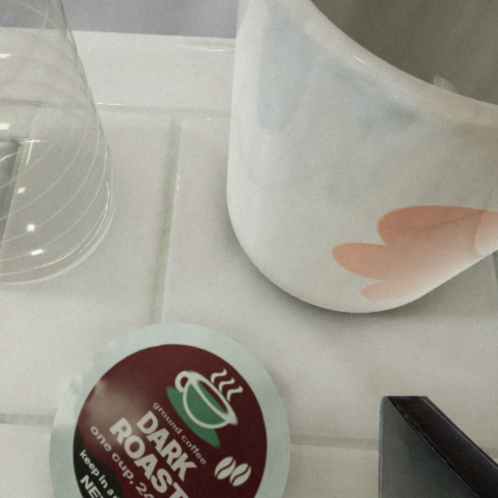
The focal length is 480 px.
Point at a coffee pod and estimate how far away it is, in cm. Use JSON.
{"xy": [176, 463], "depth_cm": 9.6}
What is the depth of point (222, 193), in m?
0.168
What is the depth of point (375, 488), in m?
0.135
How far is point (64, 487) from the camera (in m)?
0.095
